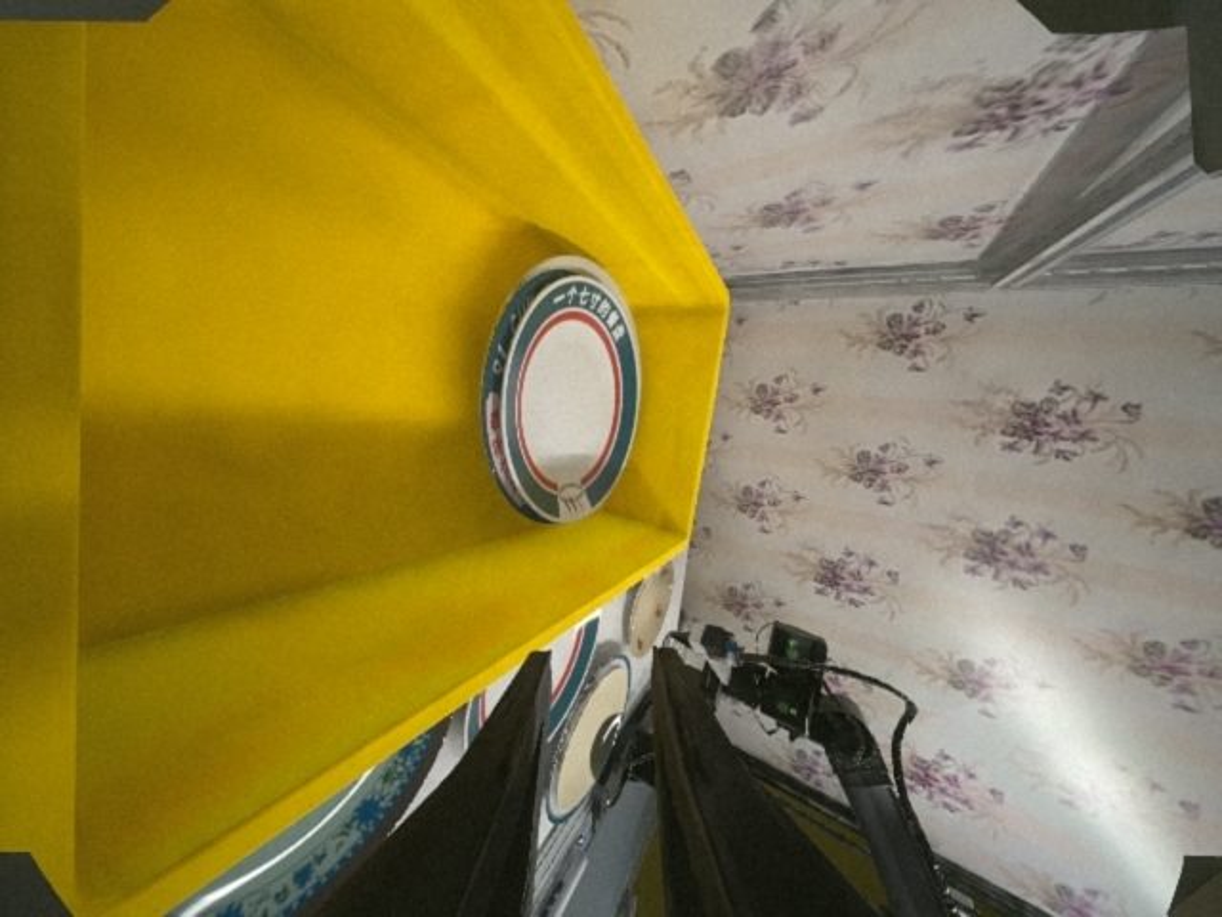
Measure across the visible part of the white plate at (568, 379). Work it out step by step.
Physical size ~ 17.7 cm
Edges: (569, 277), (569, 522)
Apparent size = 522 - 277 = 245 px
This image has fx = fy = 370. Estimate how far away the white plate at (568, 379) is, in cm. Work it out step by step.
Depth = focal length * physical size / apparent size = 370 * 17.7 / 245 = 26.7 cm
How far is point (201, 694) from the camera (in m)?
0.111
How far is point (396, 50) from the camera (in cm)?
13.5
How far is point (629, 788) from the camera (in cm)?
67.3
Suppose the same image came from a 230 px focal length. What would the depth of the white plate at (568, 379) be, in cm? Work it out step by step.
Depth = focal length * physical size / apparent size = 230 * 17.7 / 245 = 16.6 cm
